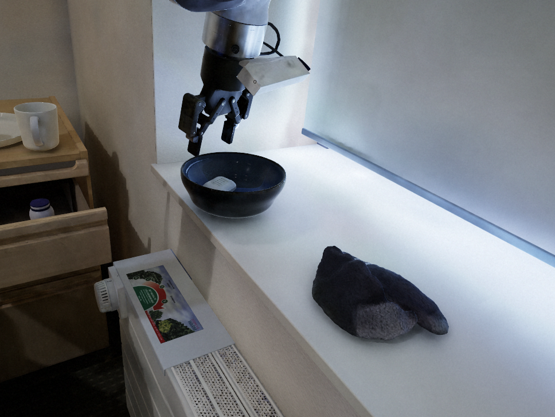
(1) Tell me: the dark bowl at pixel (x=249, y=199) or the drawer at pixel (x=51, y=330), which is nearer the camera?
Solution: The dark bowl.
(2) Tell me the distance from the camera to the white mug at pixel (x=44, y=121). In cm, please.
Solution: 95.7 centimeters.
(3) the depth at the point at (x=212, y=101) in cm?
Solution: 63.6 centimeters.
